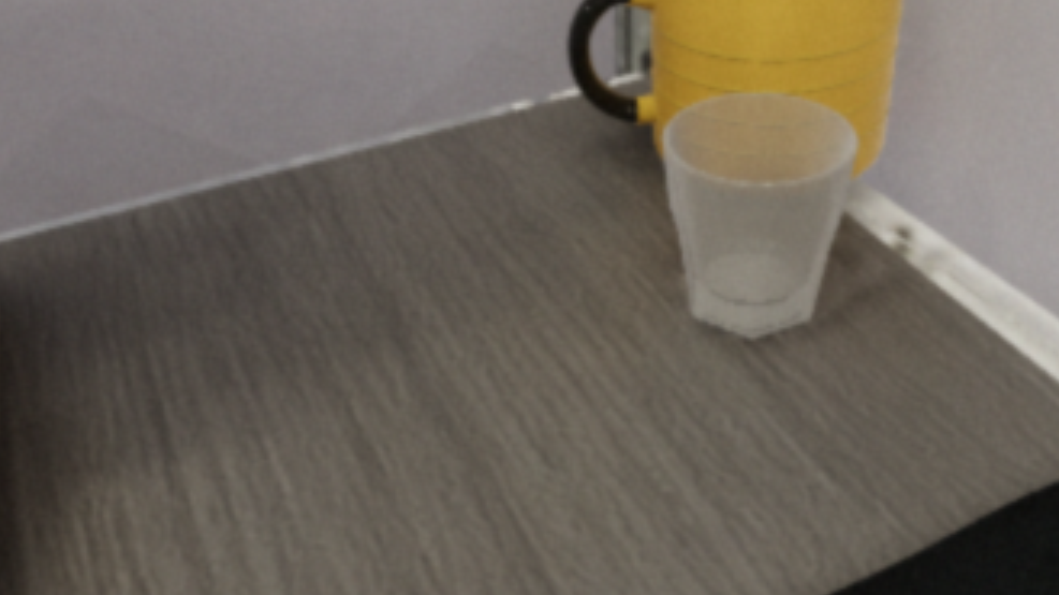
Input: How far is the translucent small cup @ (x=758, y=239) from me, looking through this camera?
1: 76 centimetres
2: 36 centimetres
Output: 2
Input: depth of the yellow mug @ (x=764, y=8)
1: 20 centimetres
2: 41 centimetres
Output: 2
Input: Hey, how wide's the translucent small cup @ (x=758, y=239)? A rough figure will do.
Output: 5 centimetres
